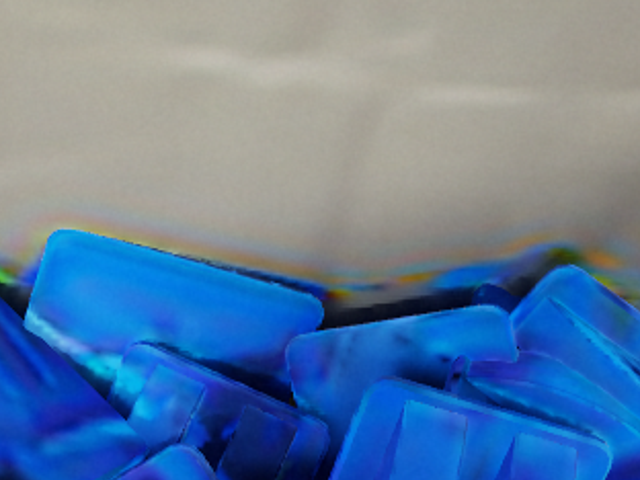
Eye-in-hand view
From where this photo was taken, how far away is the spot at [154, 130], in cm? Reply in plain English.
About 12.7 centimeters.
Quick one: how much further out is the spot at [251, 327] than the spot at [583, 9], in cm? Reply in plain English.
Looks like 4.1 centimeters.
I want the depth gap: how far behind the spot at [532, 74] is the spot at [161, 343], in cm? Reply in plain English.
Around 3.0 centimeters deeper.
